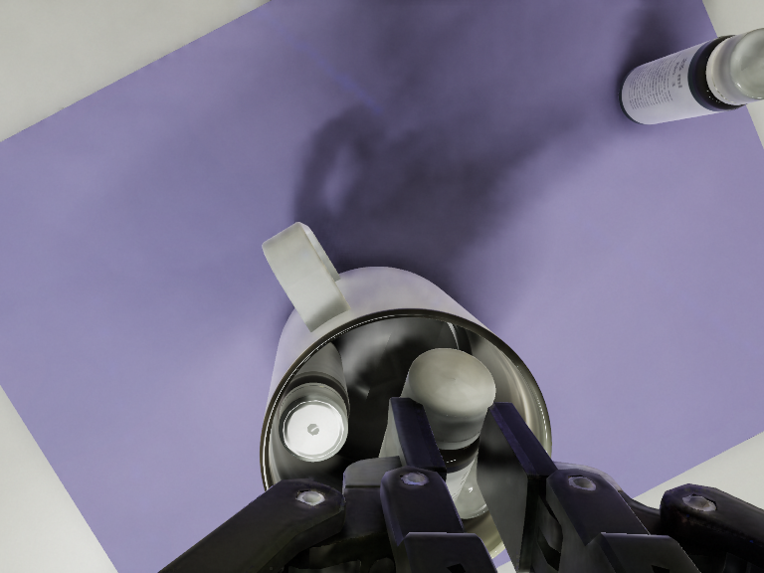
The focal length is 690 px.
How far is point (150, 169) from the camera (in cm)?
27.7
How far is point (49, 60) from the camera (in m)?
0.27
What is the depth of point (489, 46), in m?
0.28
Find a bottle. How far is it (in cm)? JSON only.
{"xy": [675, 81], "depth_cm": 23.7}
